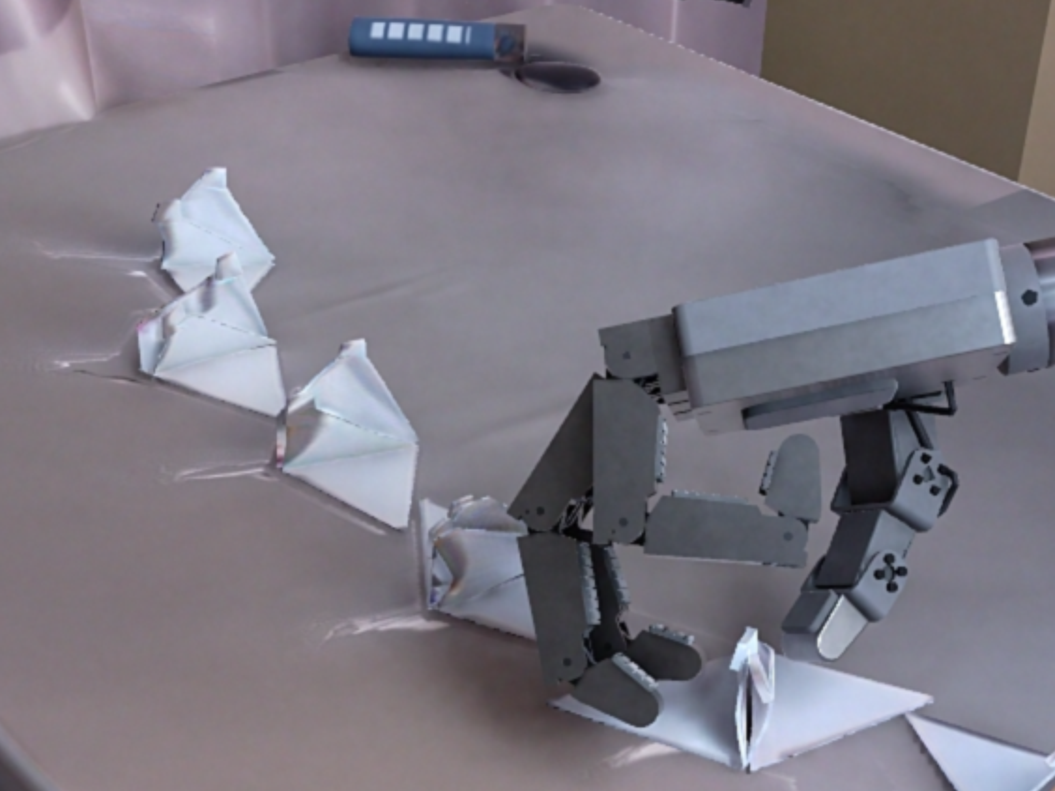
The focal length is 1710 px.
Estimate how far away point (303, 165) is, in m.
1.065
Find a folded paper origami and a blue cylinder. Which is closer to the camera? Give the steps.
Folded paper origami: pixel (831, 705), depth ≈ 63.4 cm
Blue cylinder: pixel (393, 36), depth ≈ 120.2 cm
Compare the depths: 63.4 < 120.2
Closer to the camera: folded paper origami
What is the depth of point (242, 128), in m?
1.117
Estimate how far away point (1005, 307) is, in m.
0.521
